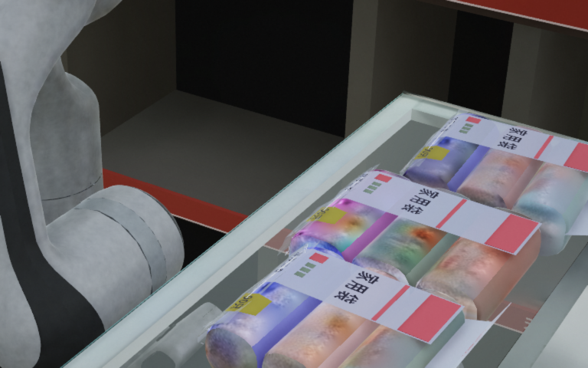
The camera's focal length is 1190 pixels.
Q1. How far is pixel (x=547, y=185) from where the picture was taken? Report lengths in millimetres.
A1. about 823 mm

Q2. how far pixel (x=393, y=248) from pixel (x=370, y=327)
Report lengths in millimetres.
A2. about 73 mm

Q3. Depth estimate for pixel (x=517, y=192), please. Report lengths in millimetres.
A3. about 832 mm

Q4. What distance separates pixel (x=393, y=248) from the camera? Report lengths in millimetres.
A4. about 752 mm

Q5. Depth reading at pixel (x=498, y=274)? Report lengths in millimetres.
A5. about 741 mm

